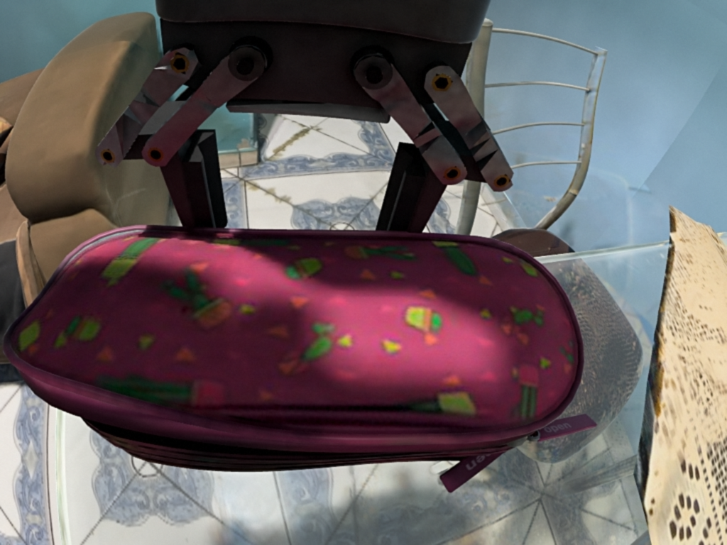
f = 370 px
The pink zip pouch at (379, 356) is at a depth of 4.2 inches.
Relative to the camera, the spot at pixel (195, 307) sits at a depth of 4.1 inches.
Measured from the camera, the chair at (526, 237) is 27.2 inches away.
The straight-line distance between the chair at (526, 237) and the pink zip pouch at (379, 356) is 26.5 inches.
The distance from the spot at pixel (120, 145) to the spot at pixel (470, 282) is 5.3 inches.
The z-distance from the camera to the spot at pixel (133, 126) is 3.9 inches.
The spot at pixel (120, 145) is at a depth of 4.0 inches.
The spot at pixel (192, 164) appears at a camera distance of 4.7 inches.
